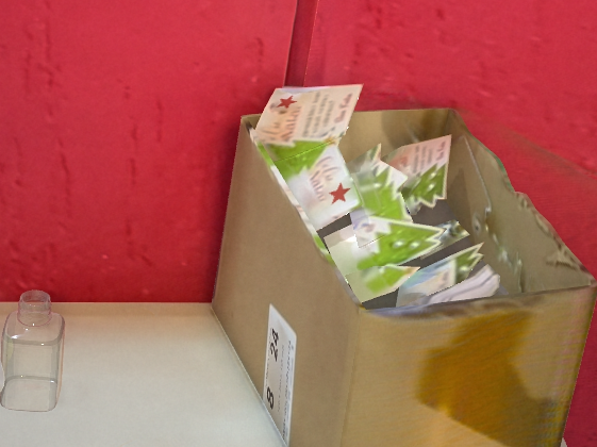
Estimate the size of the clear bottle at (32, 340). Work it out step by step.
True span ≈ 6.0 cm
Endpoints: (28, 410), (35, 290)
Span in pixels = √((35 - 28)² + (410 - 290)²) = 120 px
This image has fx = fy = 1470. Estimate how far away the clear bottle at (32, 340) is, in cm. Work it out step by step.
Distance = focal length × true span / span in pixels = 1470 × 6.0 / 120 = 73.5 cm
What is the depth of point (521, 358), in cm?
68.3
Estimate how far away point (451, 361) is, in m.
0.668
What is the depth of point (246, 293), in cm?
78.1
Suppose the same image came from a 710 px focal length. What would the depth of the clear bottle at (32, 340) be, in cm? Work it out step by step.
Distance = focal length × true span / span in pixels = 710 × 6.0 / 120 = 35.5 cm
